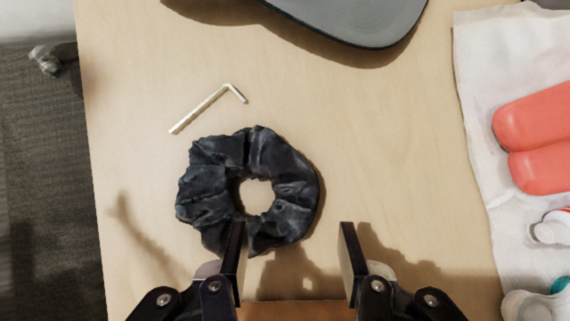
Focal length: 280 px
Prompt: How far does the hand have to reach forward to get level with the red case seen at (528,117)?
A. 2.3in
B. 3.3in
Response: A

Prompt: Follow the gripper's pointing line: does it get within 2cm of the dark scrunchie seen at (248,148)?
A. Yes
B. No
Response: B

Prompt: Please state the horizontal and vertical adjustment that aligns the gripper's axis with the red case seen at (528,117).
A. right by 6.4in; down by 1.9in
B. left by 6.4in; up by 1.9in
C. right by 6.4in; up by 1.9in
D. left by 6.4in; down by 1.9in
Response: C

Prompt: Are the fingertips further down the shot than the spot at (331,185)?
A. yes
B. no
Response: A

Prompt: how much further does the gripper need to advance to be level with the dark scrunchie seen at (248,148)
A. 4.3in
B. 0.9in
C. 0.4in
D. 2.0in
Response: D

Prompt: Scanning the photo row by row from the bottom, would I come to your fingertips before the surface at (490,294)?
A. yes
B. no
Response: B

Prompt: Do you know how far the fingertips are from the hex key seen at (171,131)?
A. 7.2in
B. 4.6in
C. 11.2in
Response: B

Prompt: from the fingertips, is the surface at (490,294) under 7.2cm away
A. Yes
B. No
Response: B

